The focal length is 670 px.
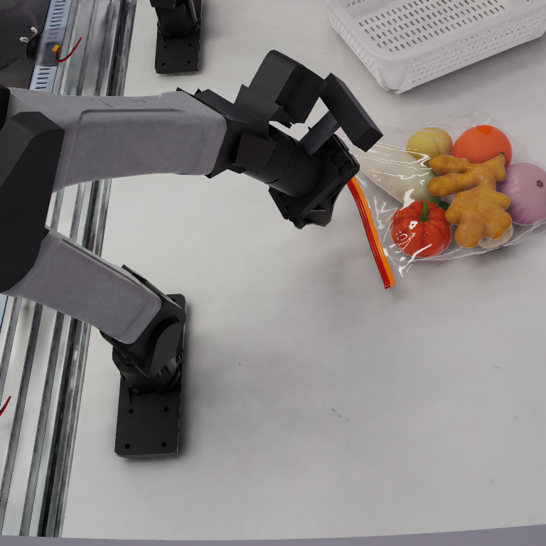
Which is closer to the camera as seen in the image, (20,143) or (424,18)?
(20,143)

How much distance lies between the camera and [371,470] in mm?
716

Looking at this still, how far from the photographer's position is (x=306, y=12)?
112.5 cm

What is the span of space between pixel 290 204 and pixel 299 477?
29.8 cm

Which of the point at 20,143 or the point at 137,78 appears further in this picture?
the point at 137,78

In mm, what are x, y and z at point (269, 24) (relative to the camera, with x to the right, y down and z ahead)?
(-5, -412, 1116)

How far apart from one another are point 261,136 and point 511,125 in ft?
1.597

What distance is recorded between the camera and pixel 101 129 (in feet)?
1.561

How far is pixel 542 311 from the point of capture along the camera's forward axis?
79.7 cm

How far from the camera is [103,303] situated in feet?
1.953

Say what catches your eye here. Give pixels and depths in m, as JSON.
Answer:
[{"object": "white plastic basket", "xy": [515, 13], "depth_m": 0.921}]

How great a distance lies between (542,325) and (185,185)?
503mm

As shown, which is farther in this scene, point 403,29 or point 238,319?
point 403,29

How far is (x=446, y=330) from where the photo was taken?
2.608 ft

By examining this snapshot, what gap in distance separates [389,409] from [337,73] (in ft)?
1.790

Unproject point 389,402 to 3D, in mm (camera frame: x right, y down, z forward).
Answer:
(131, 145, 754)

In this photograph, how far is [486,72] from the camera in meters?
1.014

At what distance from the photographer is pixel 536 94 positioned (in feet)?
3.222
